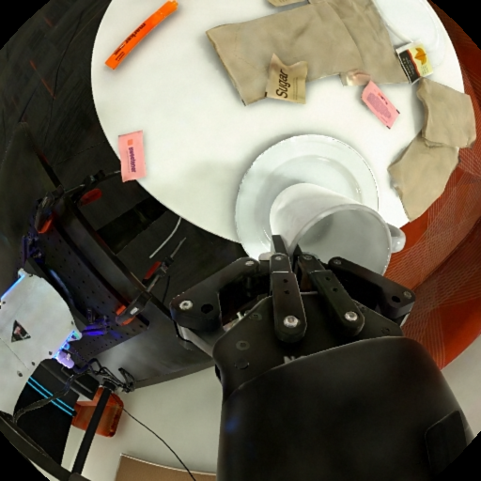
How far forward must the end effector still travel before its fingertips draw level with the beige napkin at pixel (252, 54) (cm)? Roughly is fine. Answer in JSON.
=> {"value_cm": 9}
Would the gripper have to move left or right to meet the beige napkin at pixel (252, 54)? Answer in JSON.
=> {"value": "left"}
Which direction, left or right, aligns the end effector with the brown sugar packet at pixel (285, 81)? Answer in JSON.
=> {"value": "right"}
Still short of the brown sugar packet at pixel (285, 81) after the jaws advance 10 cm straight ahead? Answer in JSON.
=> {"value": false}
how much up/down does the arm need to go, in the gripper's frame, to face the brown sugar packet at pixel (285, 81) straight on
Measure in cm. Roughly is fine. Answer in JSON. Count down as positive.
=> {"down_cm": -16}
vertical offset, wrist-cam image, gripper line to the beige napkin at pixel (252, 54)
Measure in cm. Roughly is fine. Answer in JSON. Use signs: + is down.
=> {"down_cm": -19}
